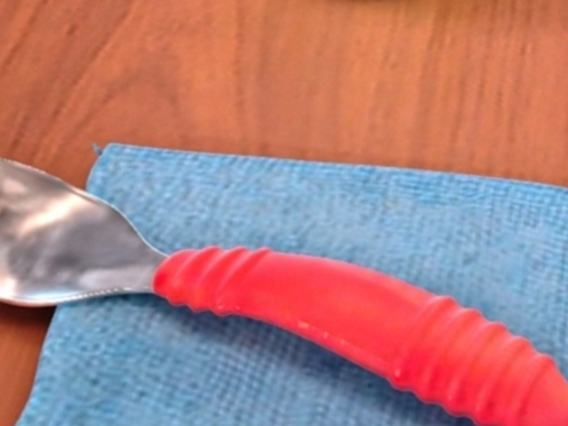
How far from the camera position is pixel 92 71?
1.565 ft

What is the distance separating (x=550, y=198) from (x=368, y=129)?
0.050 meters

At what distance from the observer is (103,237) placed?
41.7 cm

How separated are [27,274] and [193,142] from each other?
0.059m

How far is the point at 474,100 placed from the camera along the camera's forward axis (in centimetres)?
46.4

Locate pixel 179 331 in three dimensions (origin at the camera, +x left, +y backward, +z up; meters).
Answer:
(0.019, -0.399, -0.022)

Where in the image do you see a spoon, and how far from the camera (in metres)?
(329, 302), 0.378 metres

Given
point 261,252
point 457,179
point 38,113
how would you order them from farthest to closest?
point 38,113, point 457,179, point 261,252

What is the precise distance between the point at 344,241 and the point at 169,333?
40mm

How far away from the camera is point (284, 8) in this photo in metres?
0.494

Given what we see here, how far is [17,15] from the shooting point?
19.49 inches

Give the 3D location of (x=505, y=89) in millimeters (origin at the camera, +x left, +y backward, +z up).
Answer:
(-47, -467, 26)

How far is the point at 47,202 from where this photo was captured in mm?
425

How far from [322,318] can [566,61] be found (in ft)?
0.404

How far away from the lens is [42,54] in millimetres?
483

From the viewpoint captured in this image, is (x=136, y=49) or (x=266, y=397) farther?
(x=136, y=49)

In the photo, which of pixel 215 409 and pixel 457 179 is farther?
pixel 457 179

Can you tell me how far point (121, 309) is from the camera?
404mm
